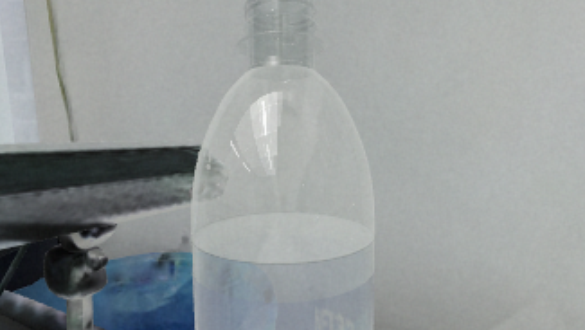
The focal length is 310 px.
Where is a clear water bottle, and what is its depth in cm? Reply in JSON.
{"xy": [310, 275], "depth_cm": 9.1}
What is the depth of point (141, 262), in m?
0.778
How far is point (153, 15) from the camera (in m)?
0.837
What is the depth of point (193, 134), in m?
0.871
